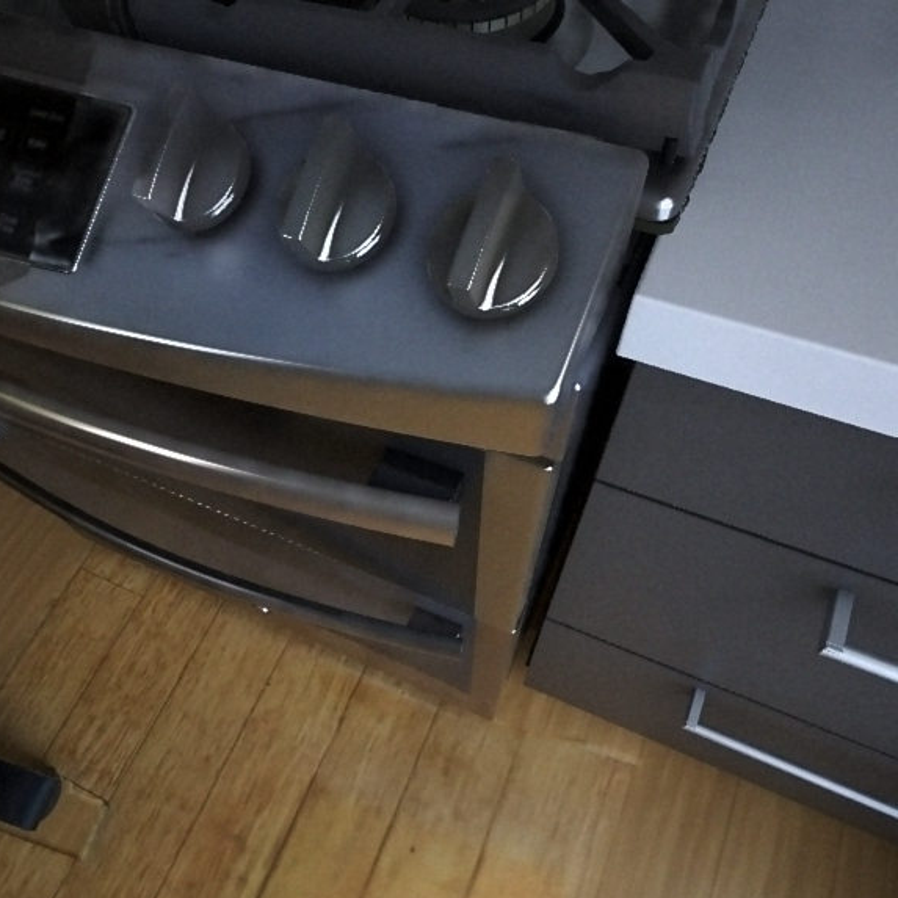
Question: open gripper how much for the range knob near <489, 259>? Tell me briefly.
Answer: Looks like 5.0 cm.

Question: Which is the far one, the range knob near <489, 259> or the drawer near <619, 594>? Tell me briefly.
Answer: the drawer

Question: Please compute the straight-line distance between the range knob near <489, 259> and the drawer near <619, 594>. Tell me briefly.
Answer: About 43.6 cm, straight-line.

